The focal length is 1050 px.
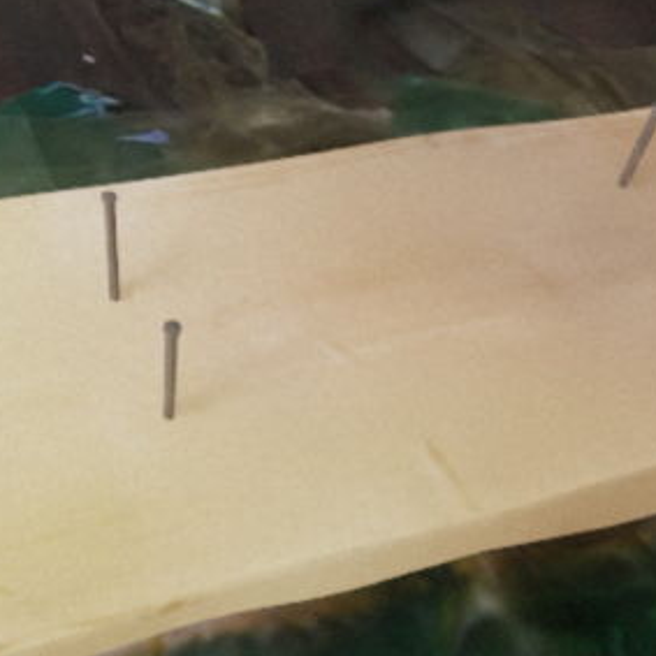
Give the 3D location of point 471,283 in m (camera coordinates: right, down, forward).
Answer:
(0.024, -0.008, 0.187)

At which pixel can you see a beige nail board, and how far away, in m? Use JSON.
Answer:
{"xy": [207, 348], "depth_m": 0.167}

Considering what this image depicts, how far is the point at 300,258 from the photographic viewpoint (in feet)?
0.60

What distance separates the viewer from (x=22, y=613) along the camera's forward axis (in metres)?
0.13

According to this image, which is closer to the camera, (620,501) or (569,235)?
(620,501)

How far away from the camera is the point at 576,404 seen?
0.571 ft

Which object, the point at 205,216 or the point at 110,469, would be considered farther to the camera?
the point at 205,216

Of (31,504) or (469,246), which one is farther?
(469,246)

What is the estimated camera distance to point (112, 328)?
166 millimetres

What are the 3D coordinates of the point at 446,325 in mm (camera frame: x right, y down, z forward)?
(19, -1, 180)

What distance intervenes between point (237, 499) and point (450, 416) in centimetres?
3.7

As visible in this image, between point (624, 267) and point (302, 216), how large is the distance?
0.191 ft

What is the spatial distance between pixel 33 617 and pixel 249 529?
0.102 ft

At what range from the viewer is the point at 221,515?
149mm

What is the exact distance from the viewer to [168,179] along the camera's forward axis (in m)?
0.19

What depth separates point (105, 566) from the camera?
14.0 centimetres

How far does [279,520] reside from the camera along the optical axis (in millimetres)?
150
